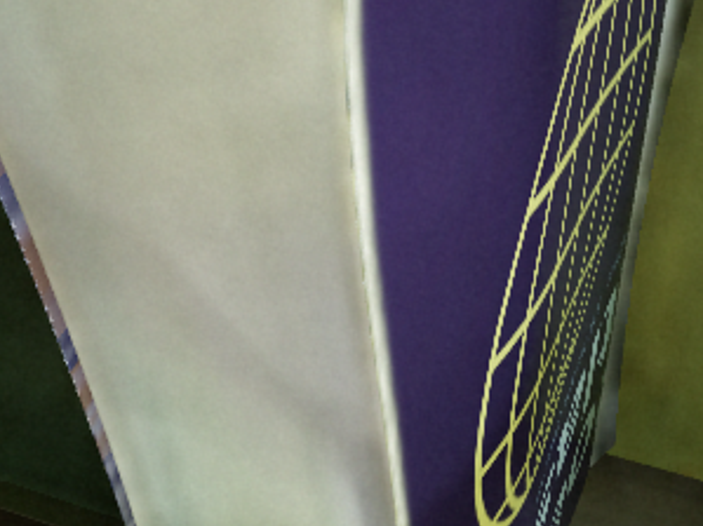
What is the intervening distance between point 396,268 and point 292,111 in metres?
0.014

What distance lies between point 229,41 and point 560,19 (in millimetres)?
35

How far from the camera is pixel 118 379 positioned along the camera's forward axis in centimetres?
9.9

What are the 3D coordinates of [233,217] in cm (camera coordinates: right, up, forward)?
(-0.7, 0.3, 7.9)

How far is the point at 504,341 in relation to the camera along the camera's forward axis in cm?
10.5

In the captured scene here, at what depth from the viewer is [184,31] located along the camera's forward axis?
69 millimetres

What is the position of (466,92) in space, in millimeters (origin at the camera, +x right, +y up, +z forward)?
(7, 10, 79)

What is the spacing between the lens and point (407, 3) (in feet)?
0.220

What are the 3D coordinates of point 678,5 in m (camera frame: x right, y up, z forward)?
(0.078, 0.062, 0.308)

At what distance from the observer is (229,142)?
7.4 cm

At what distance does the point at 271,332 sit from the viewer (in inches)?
3.41

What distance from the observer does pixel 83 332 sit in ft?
0.315

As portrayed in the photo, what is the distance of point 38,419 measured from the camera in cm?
18.7

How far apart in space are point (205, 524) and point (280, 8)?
6.0 cm

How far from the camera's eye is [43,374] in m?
0.198
